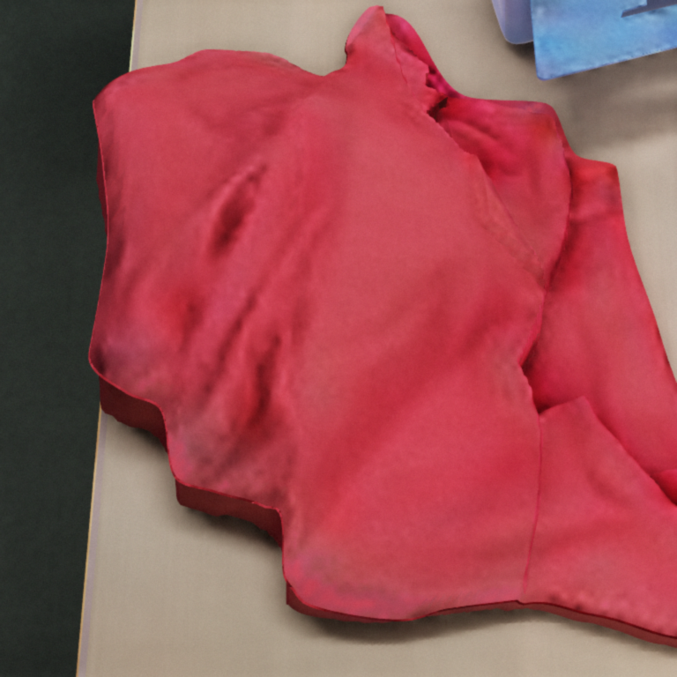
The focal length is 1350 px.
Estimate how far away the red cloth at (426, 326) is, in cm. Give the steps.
Real span: about 22.6 cm
Opposite edges: (93, 326), (657, 326)
Span in pixels = 657 - 93 = 564 px
Distance = focal length * real span / span in pixels = 1350 * 22.6 / 564 = 54.1 cm
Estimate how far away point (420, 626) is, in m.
0.518
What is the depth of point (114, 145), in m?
0.549
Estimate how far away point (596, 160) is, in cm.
57.7
